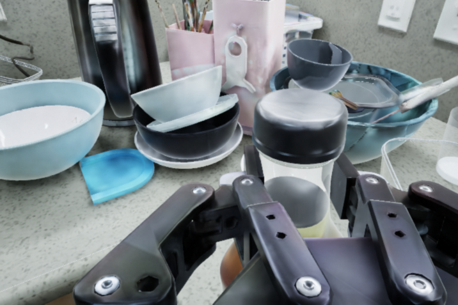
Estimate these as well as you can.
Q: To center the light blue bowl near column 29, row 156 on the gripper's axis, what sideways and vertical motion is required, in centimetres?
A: Shift 29.0 cm to the left and 9.4 cm down.
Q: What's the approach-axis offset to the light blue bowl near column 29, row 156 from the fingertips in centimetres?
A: About 22.0 cm.
